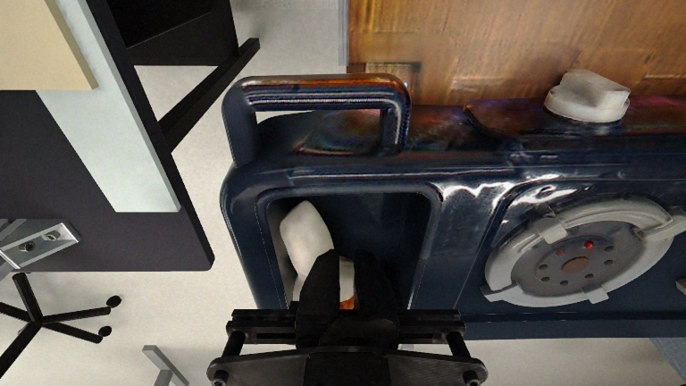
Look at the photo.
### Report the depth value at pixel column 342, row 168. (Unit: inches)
4.4

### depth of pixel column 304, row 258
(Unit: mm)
154

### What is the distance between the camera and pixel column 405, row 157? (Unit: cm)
11.1

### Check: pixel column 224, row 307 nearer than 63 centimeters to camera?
No.

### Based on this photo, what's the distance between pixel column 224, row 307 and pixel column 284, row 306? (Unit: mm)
1586

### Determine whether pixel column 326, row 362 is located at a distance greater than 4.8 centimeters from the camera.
Yes.

